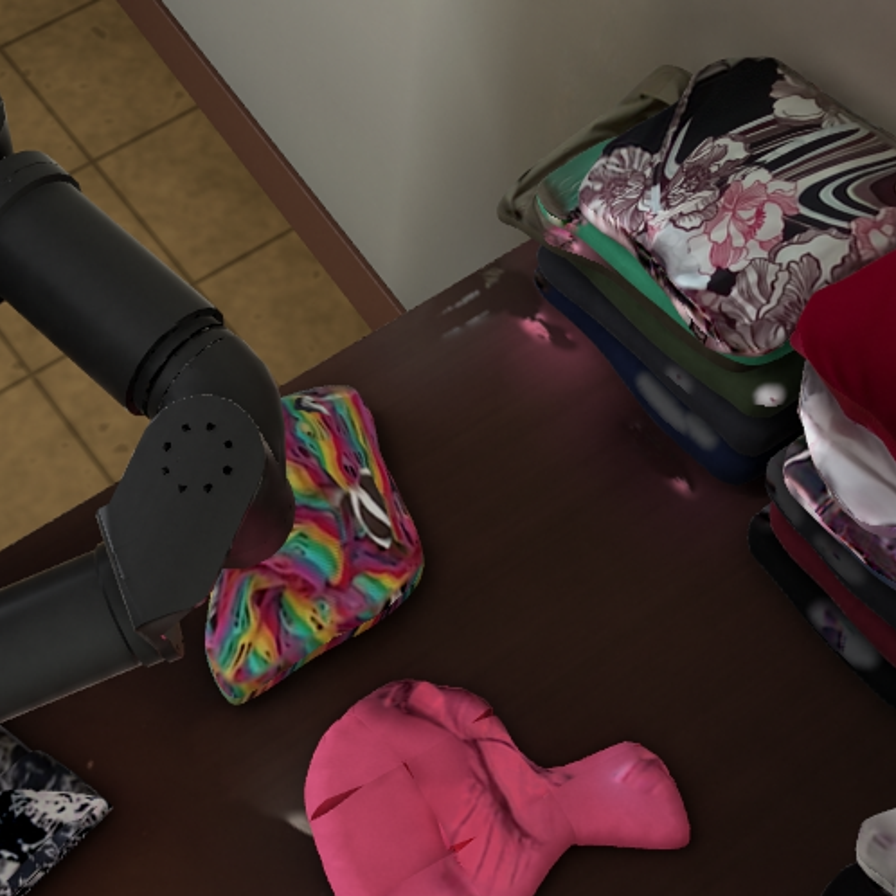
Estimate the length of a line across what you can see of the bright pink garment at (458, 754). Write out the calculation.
Real span ≈ 19.7 cm
Edge pixels: (417, 680), (534, 893)
Span in the image = √((534 - 417)² + (893 - 680)²) = 243 px
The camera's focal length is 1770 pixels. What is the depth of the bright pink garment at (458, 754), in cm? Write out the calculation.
Distance from the camera = focal length × real span / span in the image = 1770 × 19.7 / 243 = 143.5 cm
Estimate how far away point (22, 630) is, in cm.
103.1
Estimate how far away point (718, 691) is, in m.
1.49
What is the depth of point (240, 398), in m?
1.05
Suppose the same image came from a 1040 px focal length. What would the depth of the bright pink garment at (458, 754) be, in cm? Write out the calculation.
Distance from the camera = focal length × real span / span in the image = 1040 × 19.7 / 243 = 84.3 cm
